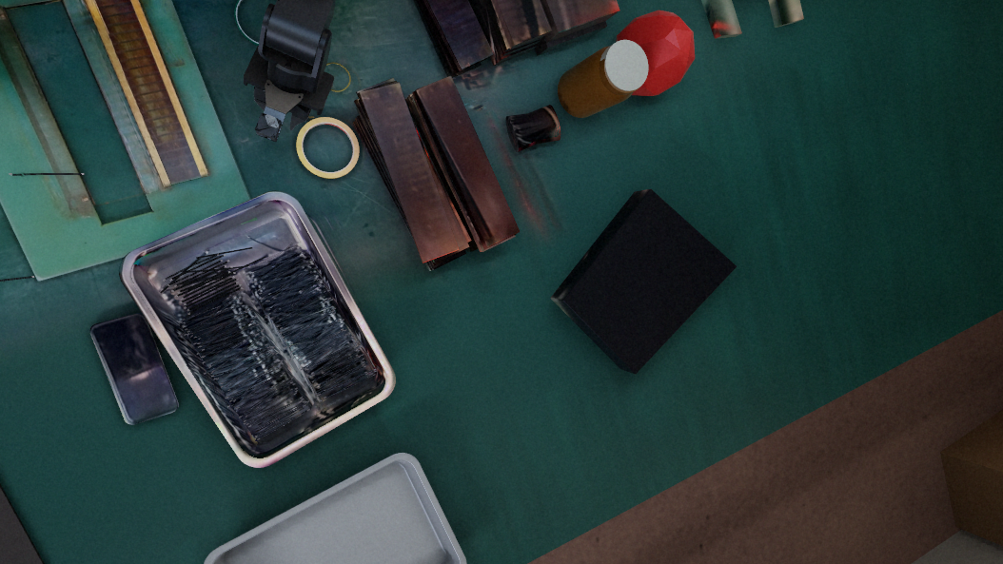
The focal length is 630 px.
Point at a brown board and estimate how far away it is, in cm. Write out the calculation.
Location: (419, 211)
Edge pixels: (379, 87), (439, 256)
Size in the image = sqrt((439 - 379)^2 + (256 - 87)^2) = 179 px
Actual size ≈ 26.9 cm
Depth = focal length * actual size / size in the image = 630 * 26.9 / 179 = 94.7 cm
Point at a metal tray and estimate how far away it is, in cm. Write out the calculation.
Location: (268, 238)
Edge pixels: (198, 221), (320, 435)
Size in the image = sqrt((320 - 198)^2 + (435 - 221)^2) = 246 px
Actual size ≈ 36.9 cm
Depth = focal length * actual size / size in the image = 630 * 36.9 / 246 = 94.5 cm
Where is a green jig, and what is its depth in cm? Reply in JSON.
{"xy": [62, 223], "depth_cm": 88.1}
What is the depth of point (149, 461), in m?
0.957
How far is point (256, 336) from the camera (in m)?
0.953
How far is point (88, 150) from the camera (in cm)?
88.8
